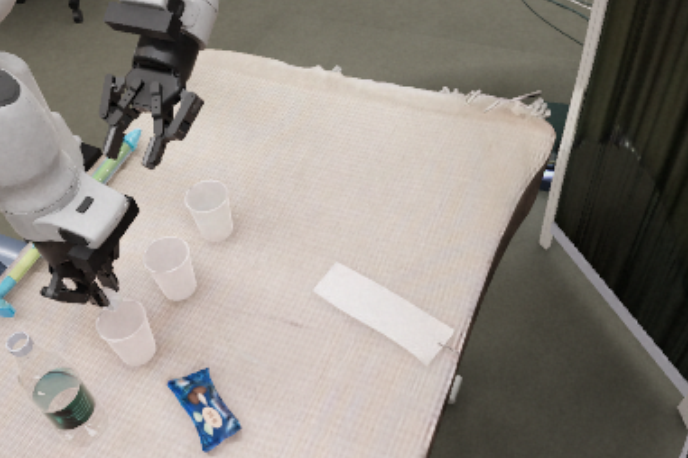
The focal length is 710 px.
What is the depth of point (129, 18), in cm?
83.8
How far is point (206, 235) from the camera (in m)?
1.12
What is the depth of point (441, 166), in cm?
119.0
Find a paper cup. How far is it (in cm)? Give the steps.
Pixel: (179, 269)
Edges: (158, 240), (187, 297)
Apparent span = √((187 − 158)² + (297 − 240)²) = 64 px
Real span ≈ 9.5 cm
Distance = focal length × real span ÷ apparent span = 710 × 9.5 ÷ 64 = 105.4 cm
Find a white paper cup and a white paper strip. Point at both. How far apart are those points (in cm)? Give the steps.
White paper cup: pixel (212, 226), depth ≈ 110.0 cm
White paper strip: pixel (356, 303), depth ≈ 102.8 cm
Difference in the image plane ≈ 24.5 cm
Depth difference = 110.0 − 102.8 = 7.2 cm
Total distance = √(difference in the image plane² + depth difference²) = √(24.5² + 7.2²) = 25.5 cm
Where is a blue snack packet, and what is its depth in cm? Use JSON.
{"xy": [204, 395], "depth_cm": 94.5}
